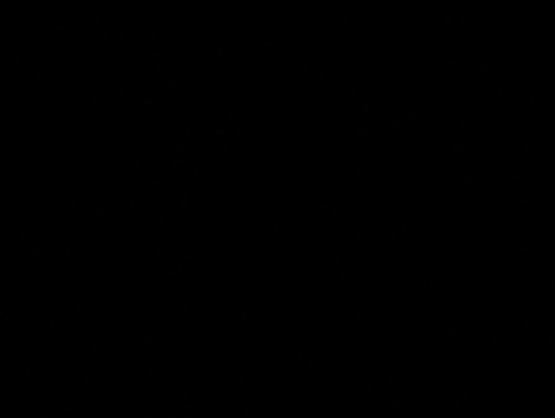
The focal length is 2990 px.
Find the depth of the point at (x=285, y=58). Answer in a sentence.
The distance between the camera and the point at (x=285, y=58) comes out to 3.97 meters.
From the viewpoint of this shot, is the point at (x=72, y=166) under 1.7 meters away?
No
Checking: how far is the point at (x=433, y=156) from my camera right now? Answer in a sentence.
The point at (x=433, y=156) lies at roughly 3.95 meters from the camera.
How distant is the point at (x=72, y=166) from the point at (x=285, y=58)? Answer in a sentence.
Between the point at (x=285, y=58) and the point at (x=72, y=166), the distance is 0.35 meters.
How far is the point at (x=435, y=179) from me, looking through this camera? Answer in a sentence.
Looking through the camera, the point at (x=435, y=179) is about 3.96 meters away.
